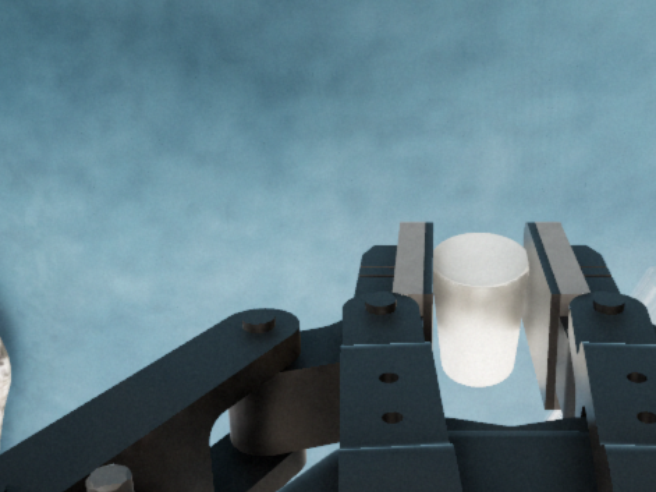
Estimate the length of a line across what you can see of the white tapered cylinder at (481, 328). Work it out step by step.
True size ≈ 3.1 cm
Edge pixels: (481, 233), (481, 386)
Apparent size = 386 - 233 = 153 px
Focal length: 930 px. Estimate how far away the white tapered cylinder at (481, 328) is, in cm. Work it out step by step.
Distance = focal length * true size / apparent size = 930 * 3.1 / 153 = 18.8 cm
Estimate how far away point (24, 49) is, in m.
0.257
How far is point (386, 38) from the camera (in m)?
0.255
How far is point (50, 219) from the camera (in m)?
0.285
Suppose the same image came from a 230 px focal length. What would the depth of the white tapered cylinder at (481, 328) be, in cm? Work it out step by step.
Distance = focal length * true size / apparent size = 230 * 3.1 / 153 = 4.7 cm
